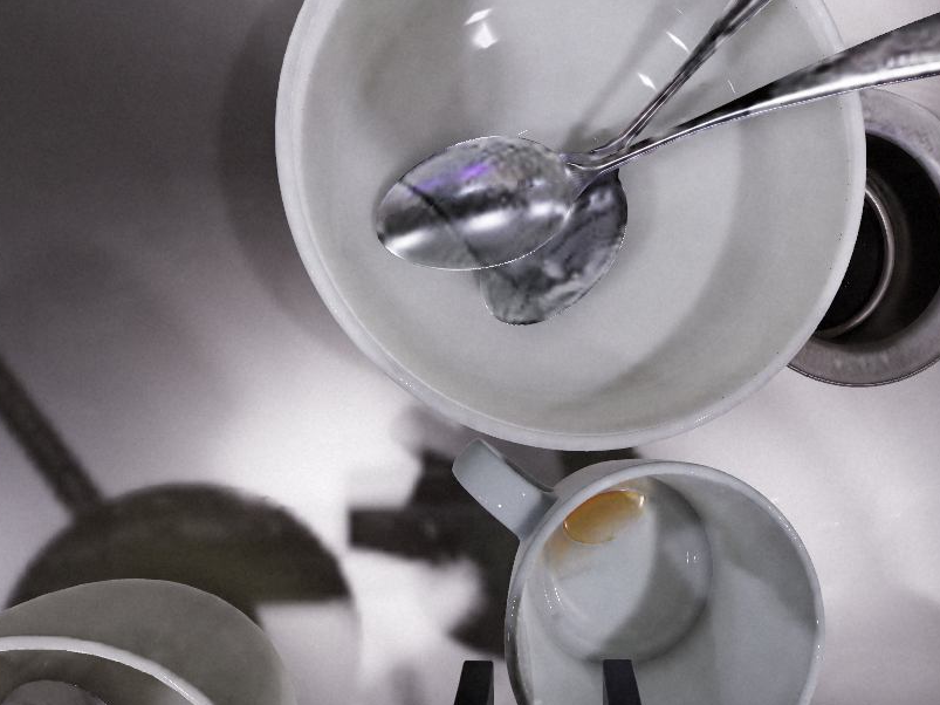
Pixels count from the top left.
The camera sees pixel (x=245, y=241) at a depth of 23.5 centimetres.
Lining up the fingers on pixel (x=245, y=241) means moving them 10.7 centimetres to the left and 11.8 centimetres up.
